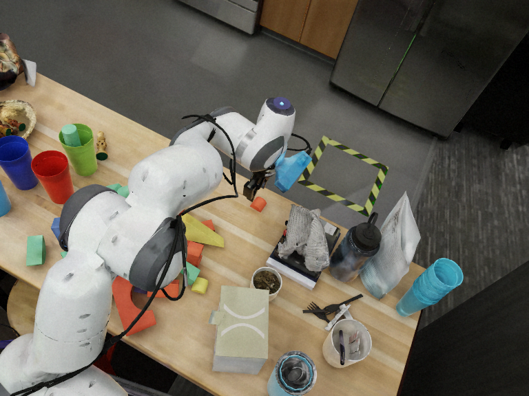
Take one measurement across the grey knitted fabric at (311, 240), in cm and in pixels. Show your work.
Actual size ≈ 12.4 cm
Edge pixels: (283, 231), (327, 245)
Size in the image = √((327 - 283)² + (245 - 231)²) = 46 px
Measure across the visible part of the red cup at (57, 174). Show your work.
Actual size ≈ 8.5 cm
Edge pixels: (42, 184), (69, 167)
Size in the image = √((69 - 42)² + (184 - 167)²) = 32 px
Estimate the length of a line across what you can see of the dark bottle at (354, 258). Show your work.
Actual size ≈ 9.0 cm
Edge pixels: (337, 246), (365, 266)
Size in the image = √((365 - 337)² + (266 - 246)²) = 34 px
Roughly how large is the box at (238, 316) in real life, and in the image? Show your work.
Actual size ≈ 21.4 cm
Edge pixels: (237, 373), (239, 286)
Size in the image = √((239 - 237)² + (373 - 286)²) = 87 px
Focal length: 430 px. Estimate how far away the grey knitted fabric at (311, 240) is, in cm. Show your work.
Depth = focal length × actual size / size in the image = 430 × 12.4 / 46 = 115.9 cm
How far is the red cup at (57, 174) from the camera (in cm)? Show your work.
Depth = focal length × actual size / size in the image = 430 × 8.5 / 32 = 114.2 cm
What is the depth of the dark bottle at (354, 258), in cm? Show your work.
Depth = focal length × actual size / size in the image = 430 × 9.0 / 34 = 113.8 cm
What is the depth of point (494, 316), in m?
1.27
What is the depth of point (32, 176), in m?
1.19
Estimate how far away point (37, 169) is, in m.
1.13
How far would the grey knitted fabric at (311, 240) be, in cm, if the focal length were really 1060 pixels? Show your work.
Depth = focal length × actual size / size in the image = 1060 × 12.4 / 46 = 285.7 cm
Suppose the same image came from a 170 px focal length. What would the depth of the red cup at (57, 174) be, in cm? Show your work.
Depth = focal length × actual size / size in the image = 170 × 8.5 / 32 = 45.2 cm
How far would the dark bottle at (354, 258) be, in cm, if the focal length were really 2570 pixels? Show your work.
Depth = focal length × actual size / size in the image = 2570 × 9.0 / 34 = 680.3 cm
